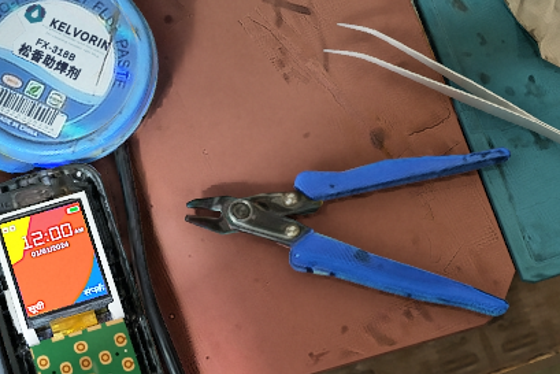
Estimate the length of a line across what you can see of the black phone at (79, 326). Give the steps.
Real span ≈ 5.0 cm
Endpoints: (6, 350), (143, 307)
Span in the image = √((143 − 6)² + (350 − 307)²) = 144 px
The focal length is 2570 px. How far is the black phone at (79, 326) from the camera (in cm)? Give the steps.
Depth = focal length × real span / span in the image = 2570 × 5.0 / 144 = 89.2 cm
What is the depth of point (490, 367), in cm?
90.2
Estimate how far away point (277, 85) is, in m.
0.927
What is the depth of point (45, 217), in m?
0.896
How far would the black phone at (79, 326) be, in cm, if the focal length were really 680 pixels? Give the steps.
Depth = focal length × real span / span in the image = 680 × 5.0 / 144 = 23.6 cm
